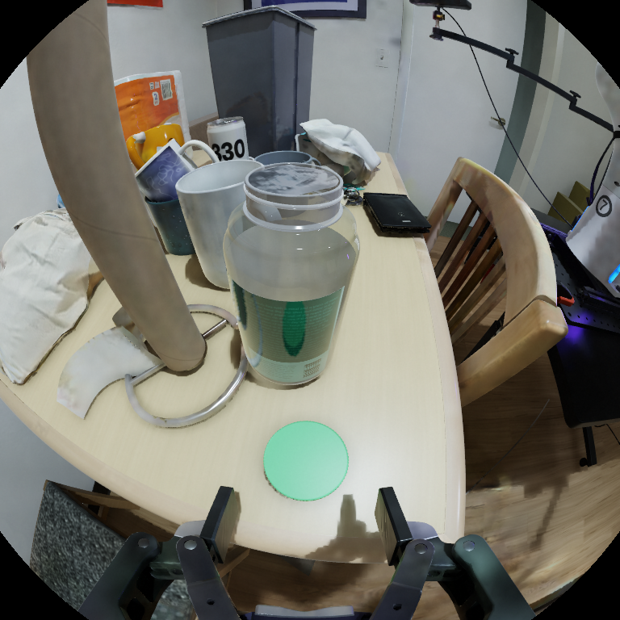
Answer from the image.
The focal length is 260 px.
Question: Identify whichever of the brown cardboard tube @ (87,192) and the chair @ (520,348) lies farther from the camera. Tell me briefly.
Answer: The chair is further.

Question: What depth does the camera see the kitchen roll holder @ (219,405) at? Tell me briefly.
Answer: The camera is 193 mm from the kitchen roll holder @ (219,405).

Question: Report the depth value at the black wallet @ (395,219). Tell me briefly.
Answer: The depth is 351 mm.

